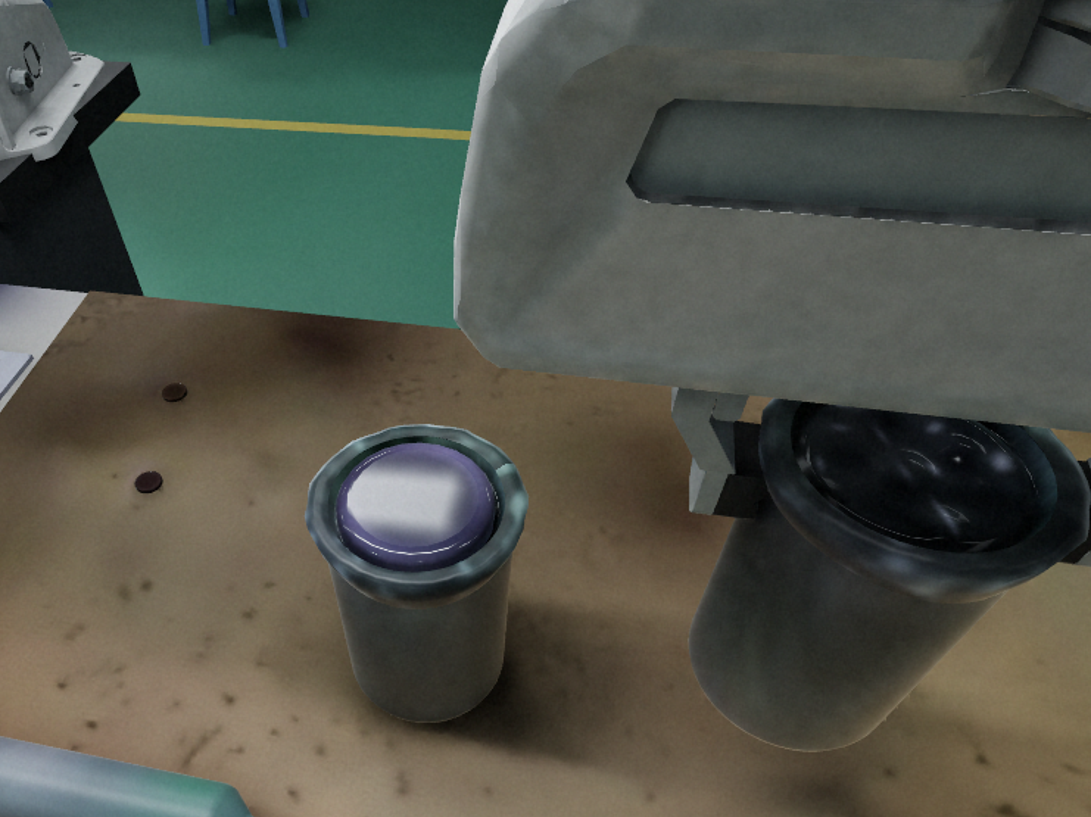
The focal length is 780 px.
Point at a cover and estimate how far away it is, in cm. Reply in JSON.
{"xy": [432, 504], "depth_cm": 22.7}
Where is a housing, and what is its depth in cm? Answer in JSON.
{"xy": [934, 532], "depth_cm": 16.0}
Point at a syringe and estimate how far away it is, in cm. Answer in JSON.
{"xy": [171, 814], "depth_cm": 24.5}
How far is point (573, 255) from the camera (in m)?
0.131
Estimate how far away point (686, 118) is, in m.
0.114
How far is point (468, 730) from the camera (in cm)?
28.8
